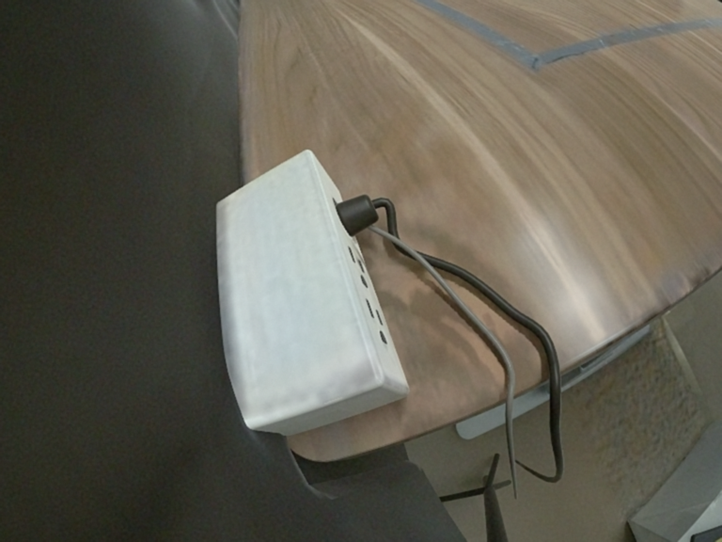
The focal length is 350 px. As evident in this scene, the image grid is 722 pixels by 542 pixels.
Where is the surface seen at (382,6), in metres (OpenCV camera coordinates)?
(0.029, -0.359, 0.376)

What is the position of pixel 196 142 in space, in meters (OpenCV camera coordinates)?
(-0.115, -0.090, 0.214)

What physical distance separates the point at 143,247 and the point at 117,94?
0.08m

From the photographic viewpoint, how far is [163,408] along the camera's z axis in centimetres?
9.0

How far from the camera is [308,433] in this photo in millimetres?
166

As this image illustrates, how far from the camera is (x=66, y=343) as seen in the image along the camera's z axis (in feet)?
0.21

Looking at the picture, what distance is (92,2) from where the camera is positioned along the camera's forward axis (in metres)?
0.10

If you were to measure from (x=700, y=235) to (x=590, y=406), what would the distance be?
887mm

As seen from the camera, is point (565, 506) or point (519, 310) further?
point (565, 506)

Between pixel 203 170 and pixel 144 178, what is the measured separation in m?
0.08

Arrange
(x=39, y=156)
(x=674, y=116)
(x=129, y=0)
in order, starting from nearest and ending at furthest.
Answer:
(x=39, y=156) → (x=129, y=0) → (x=674, y=116)

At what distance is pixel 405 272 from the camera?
0.620 ft

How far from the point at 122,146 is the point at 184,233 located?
0.06 meters

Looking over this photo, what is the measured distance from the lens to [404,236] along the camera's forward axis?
0.20 metres

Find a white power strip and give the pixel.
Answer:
(281,288)

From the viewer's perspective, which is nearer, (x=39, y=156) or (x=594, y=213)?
(x=39, y=156)

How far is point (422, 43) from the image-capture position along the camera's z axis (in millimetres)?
294

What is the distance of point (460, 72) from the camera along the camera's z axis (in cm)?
25.4
